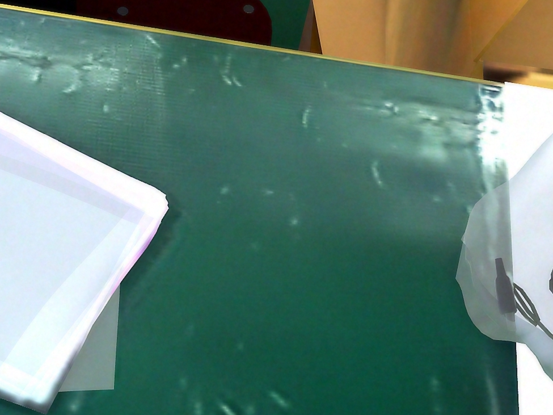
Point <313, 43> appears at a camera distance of 112 cm.
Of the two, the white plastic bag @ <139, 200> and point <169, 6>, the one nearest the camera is the white plastic bag @ <139, 200>.
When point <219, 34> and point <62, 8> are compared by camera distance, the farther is point <219, 34>.
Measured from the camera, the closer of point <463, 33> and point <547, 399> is point <547, 399>.
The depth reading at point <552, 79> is 74 cm.
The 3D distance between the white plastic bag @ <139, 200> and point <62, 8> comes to 41 cm.
